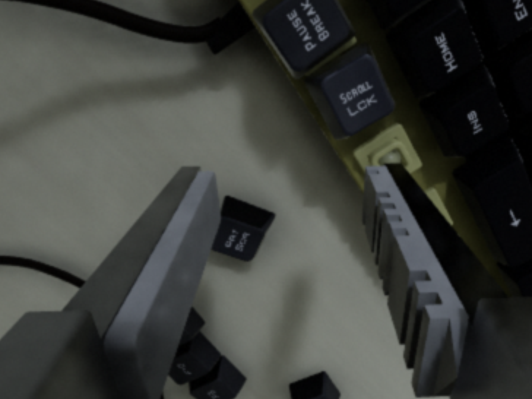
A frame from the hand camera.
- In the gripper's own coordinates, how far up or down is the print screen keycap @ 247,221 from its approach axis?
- down by 2.8 cm
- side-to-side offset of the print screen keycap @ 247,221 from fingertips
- left by 1.5 cm
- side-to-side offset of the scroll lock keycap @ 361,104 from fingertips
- right by 1.6 cm
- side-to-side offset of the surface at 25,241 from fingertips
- left by 9.3 cm
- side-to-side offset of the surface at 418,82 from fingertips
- right by 3.0 cm
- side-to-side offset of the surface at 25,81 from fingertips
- left by 7.5 cm
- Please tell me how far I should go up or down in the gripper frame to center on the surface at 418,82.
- up by 1.7 cm
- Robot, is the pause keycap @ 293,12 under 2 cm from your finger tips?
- nope
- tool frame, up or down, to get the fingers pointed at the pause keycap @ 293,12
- up
